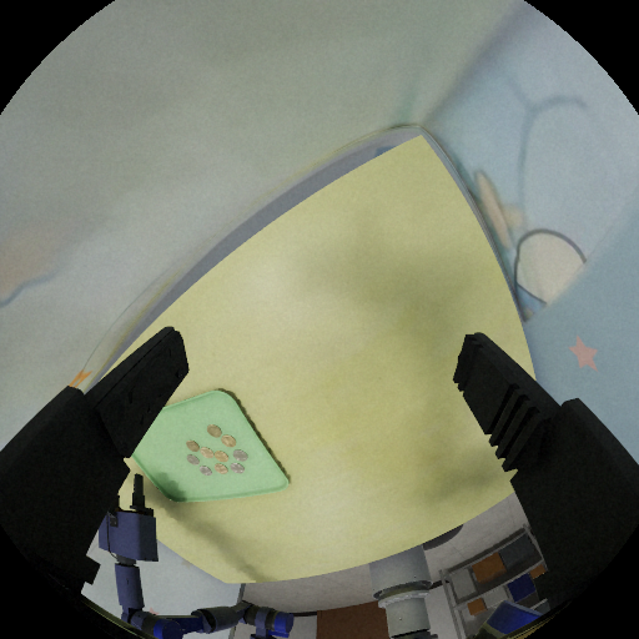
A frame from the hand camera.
In this image, the depth of the point at x=266, y=421 is roughly 33.7cm.
Along the camera's viewing axis, the green tray located at x=206, y=408 is 33.3cm out.
The distance from the camera to the point at x=454, y=439 is 34.2cm.
Out of the point at x=162, y=443 and the point at x=392, y=541, closest to the camera is the point at x=162, y=443.
